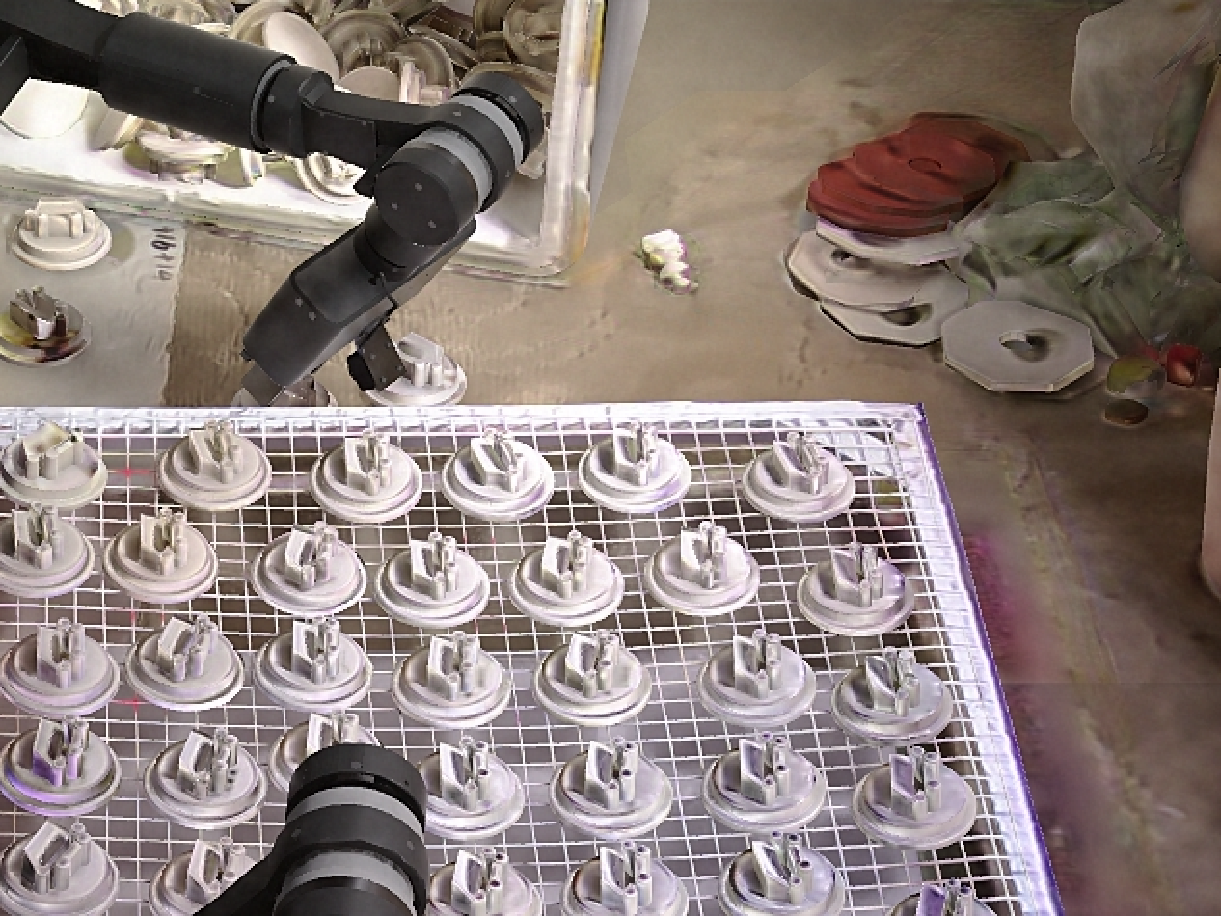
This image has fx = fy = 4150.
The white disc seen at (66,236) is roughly 0.2ft across.
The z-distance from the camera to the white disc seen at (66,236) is 8.9ft.
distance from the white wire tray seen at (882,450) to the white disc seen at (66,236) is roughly 1.9ft
